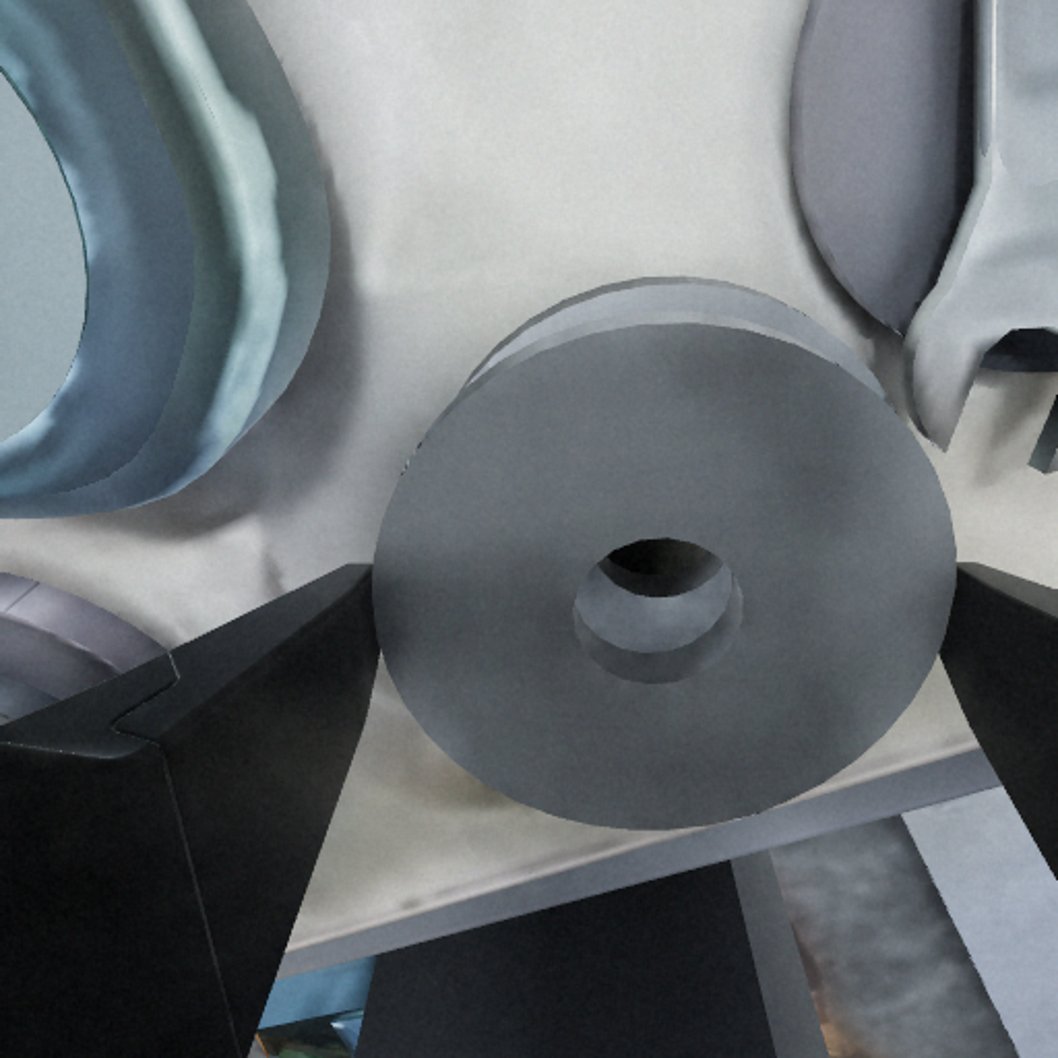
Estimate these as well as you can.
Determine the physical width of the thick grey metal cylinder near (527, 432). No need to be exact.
7 cm.
